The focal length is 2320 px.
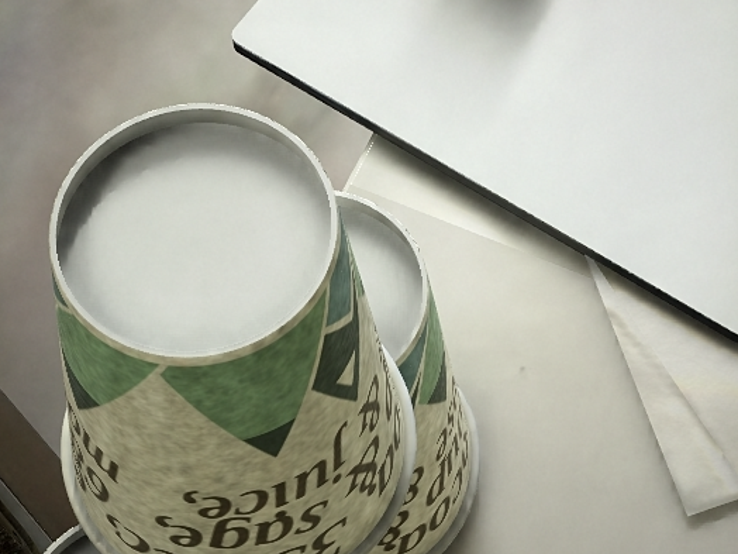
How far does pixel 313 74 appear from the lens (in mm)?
764

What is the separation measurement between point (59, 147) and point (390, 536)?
3.744ft

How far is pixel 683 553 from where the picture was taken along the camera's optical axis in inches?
27.21

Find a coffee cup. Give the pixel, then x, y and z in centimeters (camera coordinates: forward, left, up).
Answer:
(254, 291), at (48.7, 2.4, -0.3)

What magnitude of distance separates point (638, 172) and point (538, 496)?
0.11 m

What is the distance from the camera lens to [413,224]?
0.74 meters

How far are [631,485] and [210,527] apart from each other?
0.20 meters

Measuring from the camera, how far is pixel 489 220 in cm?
74.5

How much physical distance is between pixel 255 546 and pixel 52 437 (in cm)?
113.4

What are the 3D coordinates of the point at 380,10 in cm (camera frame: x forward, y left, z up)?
(77.4, -0.4, 8.9)

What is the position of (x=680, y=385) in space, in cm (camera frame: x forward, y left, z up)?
(71.3, -9.6, -3.3)

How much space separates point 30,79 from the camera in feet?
5.90

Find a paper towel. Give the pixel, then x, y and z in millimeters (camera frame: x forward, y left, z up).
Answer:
(679,420), at (708, -95, -44)

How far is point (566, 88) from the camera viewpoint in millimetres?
757

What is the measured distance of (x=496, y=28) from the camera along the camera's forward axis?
769 millimetres

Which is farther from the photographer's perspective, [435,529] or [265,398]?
[435,529]

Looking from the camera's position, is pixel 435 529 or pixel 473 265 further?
pixel 473 265

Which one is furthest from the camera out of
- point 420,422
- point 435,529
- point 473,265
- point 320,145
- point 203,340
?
point 320,145

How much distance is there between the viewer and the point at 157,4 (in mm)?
1826
